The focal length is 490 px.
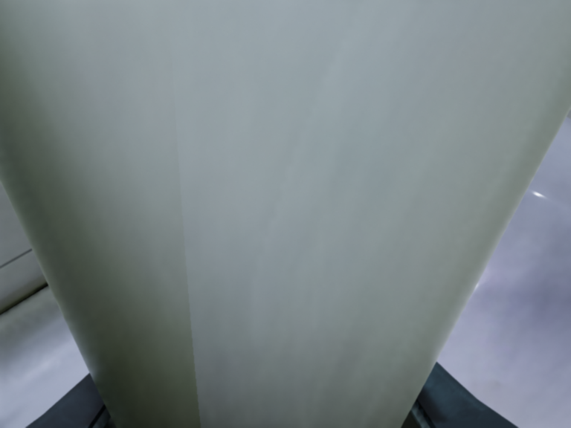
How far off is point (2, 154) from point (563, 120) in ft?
0.137

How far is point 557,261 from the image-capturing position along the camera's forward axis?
620mm

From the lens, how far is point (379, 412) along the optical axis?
47mm

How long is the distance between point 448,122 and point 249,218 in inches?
0.56

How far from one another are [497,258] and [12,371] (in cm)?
59.1

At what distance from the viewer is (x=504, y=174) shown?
0.032 m

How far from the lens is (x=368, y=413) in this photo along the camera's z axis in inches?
1.83

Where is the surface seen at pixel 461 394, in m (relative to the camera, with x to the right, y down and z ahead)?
(0.023, 0.024, 0.064)

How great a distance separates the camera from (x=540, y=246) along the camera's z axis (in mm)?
637

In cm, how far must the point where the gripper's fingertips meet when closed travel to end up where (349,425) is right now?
5.2

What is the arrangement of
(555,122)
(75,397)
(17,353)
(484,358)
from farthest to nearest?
(484,358) > (17,353) > (75,397) > (555,122)

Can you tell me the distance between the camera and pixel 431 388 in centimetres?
6.6

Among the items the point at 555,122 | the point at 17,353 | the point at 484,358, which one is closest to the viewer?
the point at 555,122

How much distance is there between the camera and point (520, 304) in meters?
0.634

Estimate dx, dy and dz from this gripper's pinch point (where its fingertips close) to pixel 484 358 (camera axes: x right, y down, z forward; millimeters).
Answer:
(259, 160, 523)

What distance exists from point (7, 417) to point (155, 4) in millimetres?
522

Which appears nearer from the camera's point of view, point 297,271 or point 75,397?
point 297,271

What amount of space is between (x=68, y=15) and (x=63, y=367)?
515 mm

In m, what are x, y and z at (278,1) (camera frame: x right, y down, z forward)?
(0.000, -0.012, 0.027)

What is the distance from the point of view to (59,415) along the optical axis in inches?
2.41

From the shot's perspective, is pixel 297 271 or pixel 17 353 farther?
pixel 17 353

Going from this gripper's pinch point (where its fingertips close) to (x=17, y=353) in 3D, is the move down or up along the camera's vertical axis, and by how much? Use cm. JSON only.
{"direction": "down", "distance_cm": 10.9}

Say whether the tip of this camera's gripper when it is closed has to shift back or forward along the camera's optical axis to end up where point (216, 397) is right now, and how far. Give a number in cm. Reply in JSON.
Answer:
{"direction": "back", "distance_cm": 5.3}

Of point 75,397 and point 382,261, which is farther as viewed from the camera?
point 75,397

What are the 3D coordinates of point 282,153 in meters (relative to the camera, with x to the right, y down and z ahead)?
(0.000, -0.004, 0.031)

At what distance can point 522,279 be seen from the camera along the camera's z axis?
0.642 meters
